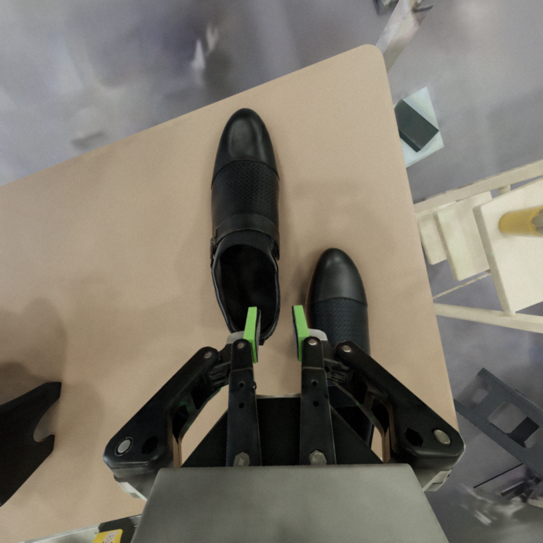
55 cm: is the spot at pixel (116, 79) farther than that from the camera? Yep.
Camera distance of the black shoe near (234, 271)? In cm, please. 25.4
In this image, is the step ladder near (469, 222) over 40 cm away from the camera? Yep.
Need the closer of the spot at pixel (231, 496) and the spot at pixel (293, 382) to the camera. spot at pixel (231, 496)
